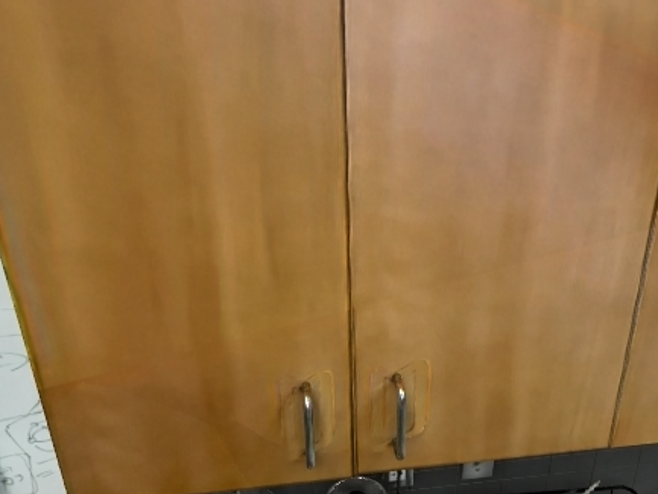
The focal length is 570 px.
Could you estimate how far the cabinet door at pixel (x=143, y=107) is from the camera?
0.527 m
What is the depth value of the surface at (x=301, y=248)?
0.598 m
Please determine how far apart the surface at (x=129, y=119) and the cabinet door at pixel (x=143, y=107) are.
0.017 m
